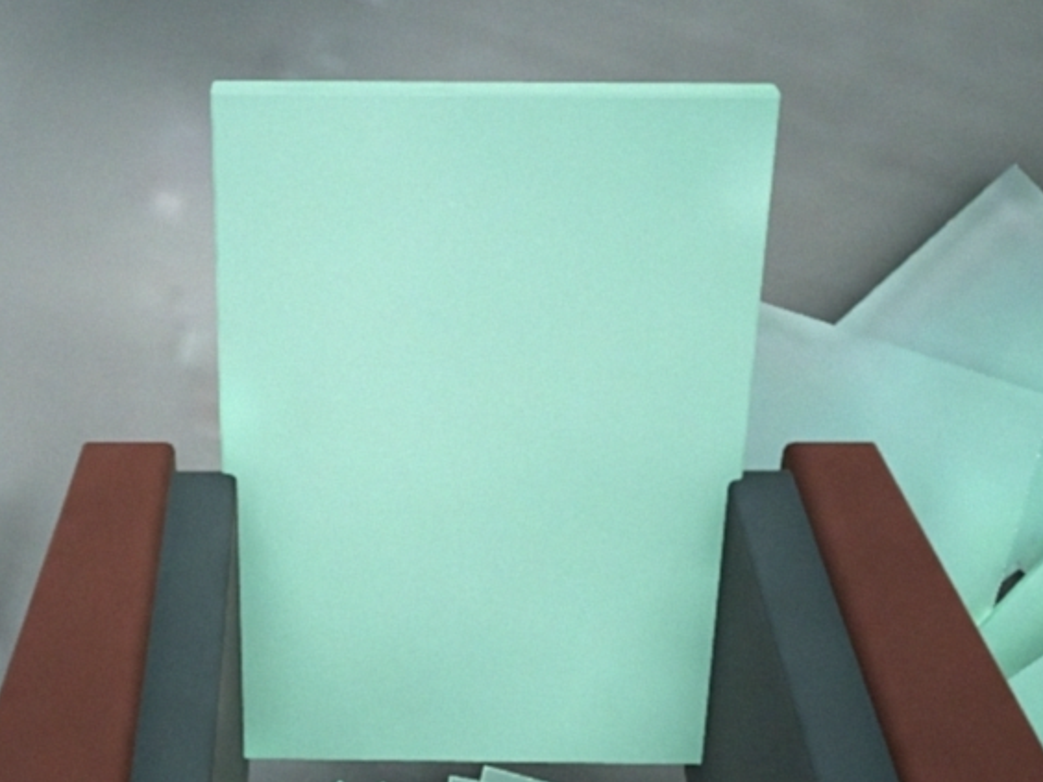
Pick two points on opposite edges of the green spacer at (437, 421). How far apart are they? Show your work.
Actual size ≈ 2.4 cm
Edge pixels: (220, 420), (747, 423)
Size in the image = √((747 − 220)² + (423 − 420)²) = 527 px
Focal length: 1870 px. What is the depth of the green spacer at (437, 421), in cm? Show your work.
Depth = focal length × actual size / size in the image = 1870 × 2.4 / 527 = 8.5 cm
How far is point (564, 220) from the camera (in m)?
0.081
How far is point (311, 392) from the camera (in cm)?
8.4
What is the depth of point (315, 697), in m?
0.091
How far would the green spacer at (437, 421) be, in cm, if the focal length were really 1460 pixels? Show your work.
Depth = focal length × actual size / size in the image = 1460 × 2.4 / 527 = 6.6 cm
